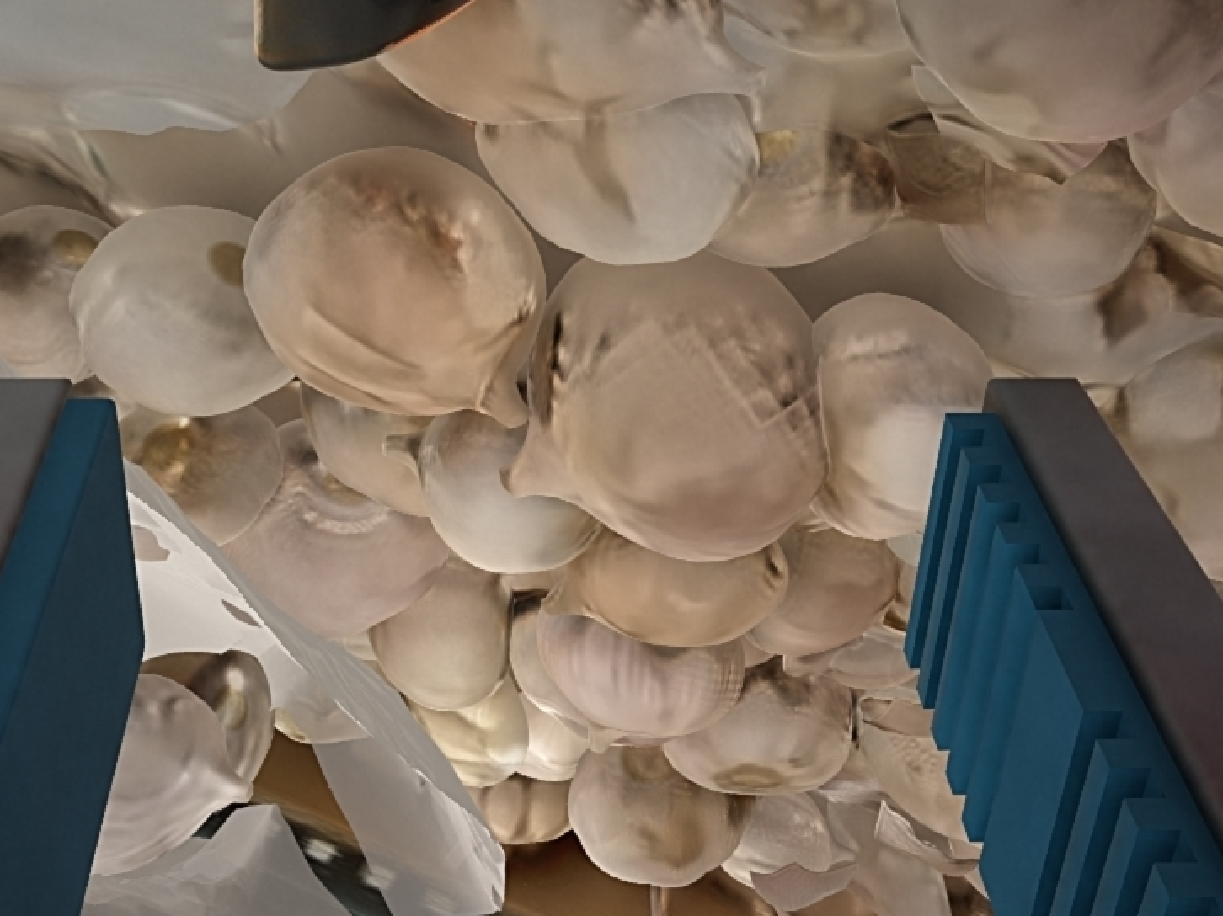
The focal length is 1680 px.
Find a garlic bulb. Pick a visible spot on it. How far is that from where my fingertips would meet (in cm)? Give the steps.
Where the fingertips would meet: pixel (527, 524), depth ≈ 11.5 cm
Garlic bulb: pixel (465, 280), depth ≈ 33.4 cm
Ahead = object depth − fingertip depth = 33.4 − 11.5 = 21.9 cm
Right of the fingertips ≈ -0.3 cm
Down from the fingertips ≈ -2.9 cm
Total distance = √(ahead² + right² + down²) = √(21.9² + (-0.3)² + (-2.9)²) = 22.1 cm
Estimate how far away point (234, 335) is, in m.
0.379
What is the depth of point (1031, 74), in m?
0.267
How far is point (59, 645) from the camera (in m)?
0.094
